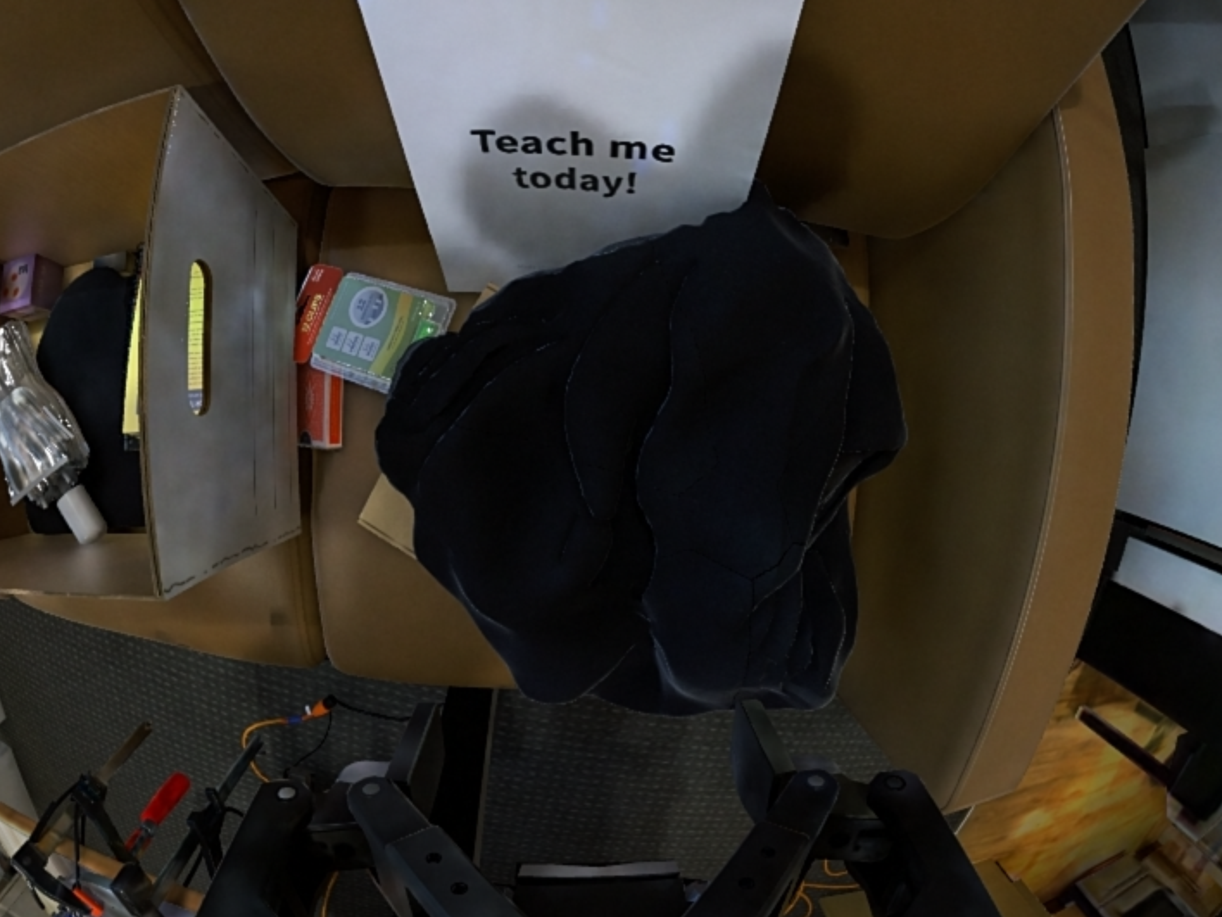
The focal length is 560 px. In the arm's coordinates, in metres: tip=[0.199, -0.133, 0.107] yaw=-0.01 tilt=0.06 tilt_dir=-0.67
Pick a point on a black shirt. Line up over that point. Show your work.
Black shirt: at (625, 418)
Where the gripper would land: (562, 532)
Gap right in the image ≈ 0.037 m
Gap up in the image ≈ 0.072 m
Image right, in the arm's axes = (cos(yaw), sin(yaw)) = (cos(-0.01), sin(-0.01)) = (1.000, -0.010)
Image up, in the arm's axes = (-sin(yaw), cos(yaw)) = (0.010, 1.000)
Move = gap right · image right + gap up · image up = 0.037 · (1.000, -0.010) + 0.072 · (0.010, 1.000) = (0.038, 0.072) m
New position = tip + move = (0.199, -0.133) + (0.038, 0.072) = (0.237, -0.061) m
Length of the move = √(0.038² + 0.072²) = 0.081 m
Lined up to begin with (within 0.02 m)? 0.081 ≥ 0.02, so no
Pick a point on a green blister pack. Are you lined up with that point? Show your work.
Green blister pack: at (332, 325)
Where the gripper would land: (562, 532)
Gap right in the image ≈ -0.200 m
Gap up in the image ≈ 0.145 m
Image right, in the arm's axes = (cos(yaw), sin(yaw)) = (cos(-0.01), sin(-0.01)) = (1.000, -0.010)
Image up, in the arm's axes = (-sin(yaw), cos(yaw)) = (0.010, 1.000)
Move = gap right · image right + gap up · image up = -0.200 · (1.000, -0.010) + 0.145 · (0.010, 1.000) = (-0.199, 0.147) m
New position = tip + move = (0.199, -0.133) + (-0.199, 0.147) = (0.000, 0.014) m
Length of the move = √((-0.199)² + 0.147²) = 0.247 m
Lined up (within 0.02 m)? 0.247 ≥ 0.02, so no
